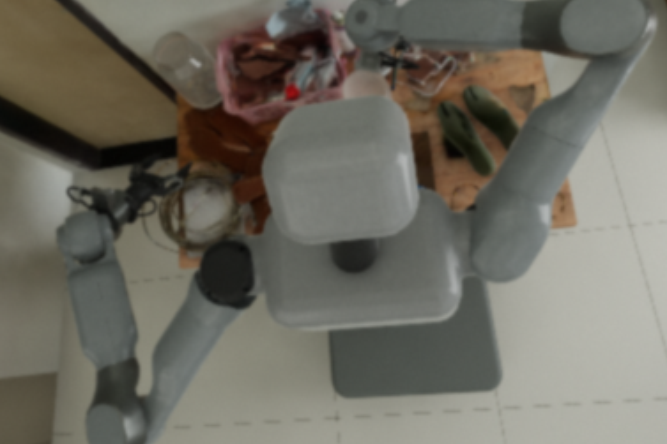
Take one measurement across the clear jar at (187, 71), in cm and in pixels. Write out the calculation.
Actual span: about 14.7 cm
Edges: (171, 88), (208, 51)
Span in the image = sqrt((208 - 171)^2 + (88 - 51)^2) = 52 px
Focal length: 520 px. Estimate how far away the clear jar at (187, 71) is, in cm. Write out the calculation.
Depth = focal length * actual span / span in the image = 520 * 14.7 / 52 = 147.0 cm
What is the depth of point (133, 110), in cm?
222.4
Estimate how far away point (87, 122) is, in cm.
230.6
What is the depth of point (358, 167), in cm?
46.8
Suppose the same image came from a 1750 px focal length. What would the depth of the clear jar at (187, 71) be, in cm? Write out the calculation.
Depth = focal length * actual span / span in the image = 1750 * 14.7 / 52 = 494.7 cm
